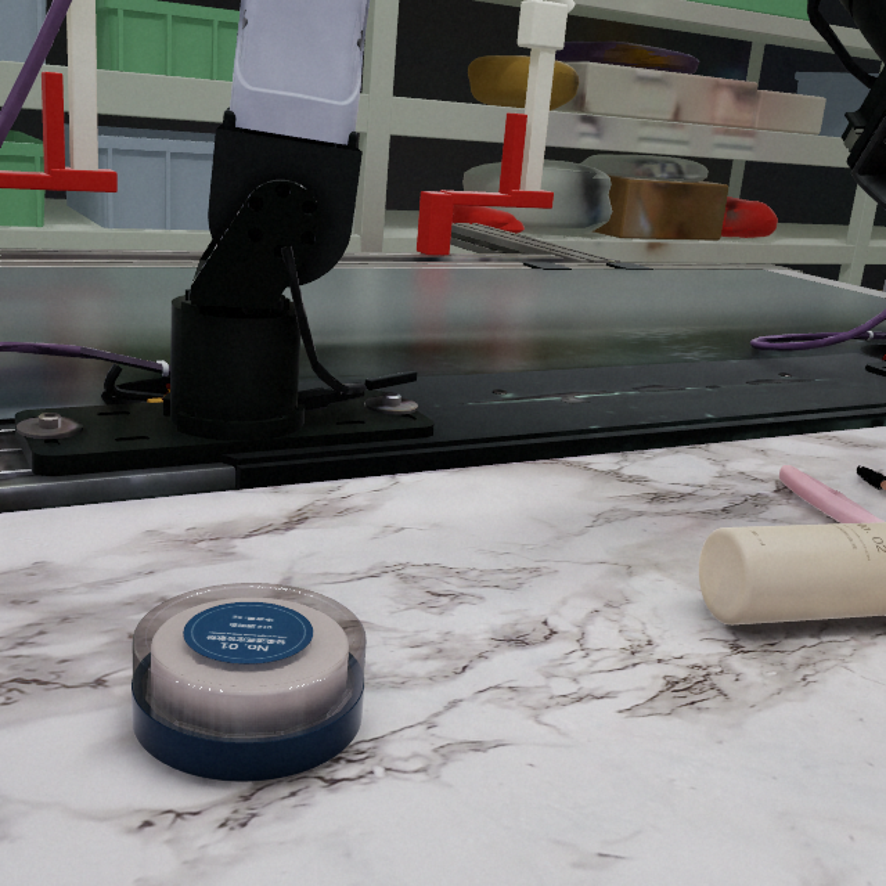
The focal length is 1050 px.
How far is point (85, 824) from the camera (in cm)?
24.6
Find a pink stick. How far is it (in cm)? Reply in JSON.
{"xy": [832, 500], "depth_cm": 48.8}
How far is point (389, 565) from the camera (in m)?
0.398
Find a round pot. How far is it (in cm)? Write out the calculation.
Position in the image: (249, 649)
Edge pixels: (133, 662), (365, 662)
Span in pixels = 365 - 133 = 232 px
Actual span ≈ 6.0 cm
Depth = focal length × actual span / span in pixels = 1050 × 6.0 / 232 = 27.2 cm
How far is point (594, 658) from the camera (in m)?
0.343
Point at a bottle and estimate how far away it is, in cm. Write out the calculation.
Position in the image: (849, 561)
Edge pixels: (791, 525), (794, 621)
Span in pixels = √((794 - 791)² + (621 - 525)²) = 96 px
Actual span ≈ 3.4 cm
Depth = focal length × actual span / span in pixels = 1050 × 3.4 / 96 = 37.2 cm
